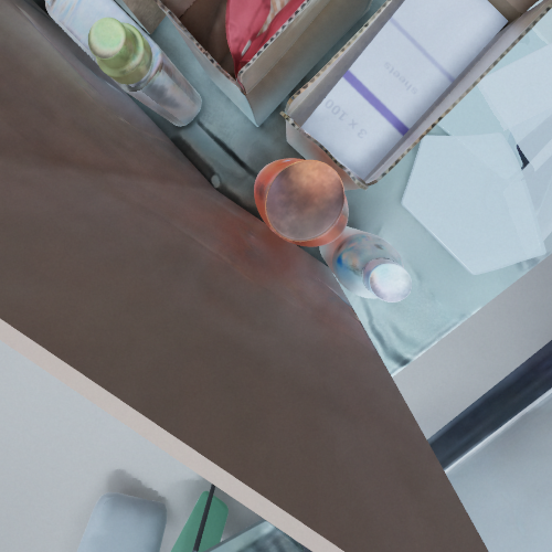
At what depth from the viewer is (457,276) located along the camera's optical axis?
476 mm

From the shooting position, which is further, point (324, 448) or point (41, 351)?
point (324, 448)

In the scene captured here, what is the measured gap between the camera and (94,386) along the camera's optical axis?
63mm

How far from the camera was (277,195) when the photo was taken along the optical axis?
0.169m

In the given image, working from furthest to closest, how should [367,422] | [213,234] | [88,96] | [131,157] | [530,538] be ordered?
1. [530,538]
2. [88,96]
3. [131,157]
4. [213,234]
5. [367,422]

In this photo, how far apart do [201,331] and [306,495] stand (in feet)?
0.168

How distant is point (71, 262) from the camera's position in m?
0.090

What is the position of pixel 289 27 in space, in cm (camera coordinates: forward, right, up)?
(24.2, 1.1, 21.1)

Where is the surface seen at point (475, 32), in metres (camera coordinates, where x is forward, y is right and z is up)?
(0.291, 0.195, 0.242)

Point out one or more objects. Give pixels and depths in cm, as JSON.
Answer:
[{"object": "white sheet", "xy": [538, 105], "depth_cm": 38.3}, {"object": "white carton", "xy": [350, 113], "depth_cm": 31.3}]

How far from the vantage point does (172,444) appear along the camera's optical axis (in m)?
0.065

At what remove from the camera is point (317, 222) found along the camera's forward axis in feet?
0.562

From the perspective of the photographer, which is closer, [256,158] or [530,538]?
[256,158]

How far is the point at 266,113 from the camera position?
16.06 inches

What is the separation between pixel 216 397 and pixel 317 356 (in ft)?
0.238

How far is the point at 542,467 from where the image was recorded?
0.853 metres

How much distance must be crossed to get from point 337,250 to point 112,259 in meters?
0.243

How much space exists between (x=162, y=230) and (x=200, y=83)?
0.373 m
